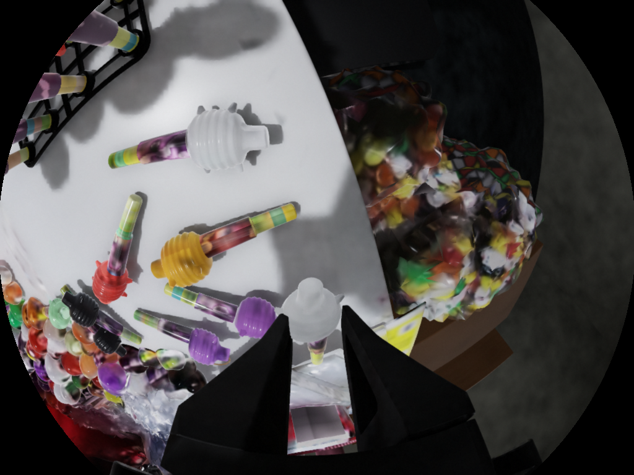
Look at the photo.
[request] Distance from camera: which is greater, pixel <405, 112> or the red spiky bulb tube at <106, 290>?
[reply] pixel <405, 112>
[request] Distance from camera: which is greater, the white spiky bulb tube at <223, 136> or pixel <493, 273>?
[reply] pixel <493, 273>
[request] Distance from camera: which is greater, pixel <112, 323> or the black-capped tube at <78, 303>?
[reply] pixel <112, 323>
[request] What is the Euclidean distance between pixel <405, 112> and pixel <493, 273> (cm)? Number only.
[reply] 35.4
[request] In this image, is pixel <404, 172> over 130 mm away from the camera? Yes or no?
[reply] yes
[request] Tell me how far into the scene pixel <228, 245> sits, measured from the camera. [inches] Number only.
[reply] 4.1
